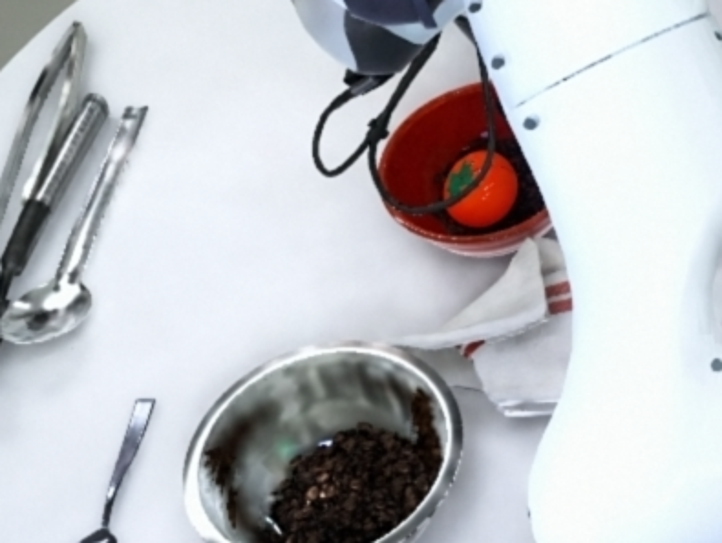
The metal utensil at <44, 302> appears at a camera distance of 220 centimetres.
The distance separating the steel bowl at <313, 403> and the metal utensil at <44, 302> is roughly 29 centimetres.
The spot at <145, 401> lies at roughly 210 centimetres from the camera.
The distance from the spatula at <95, 106> to the spot at <516, 116> is 103 centimetres.
Looking at the spot at <556, 181> and the spot at <101, 209>, the one further back is the spot at <101, 209>.
The Euclidean distance from the spot at <6, 97> to the spot at <145, 401> measures 39 centimetres.
The camera is separated from the steel bowl at <313, 403> by 201 centimetres.
The distance of the spot at <556, 181> from the spot at <101, 209> is about 99 centimetres.
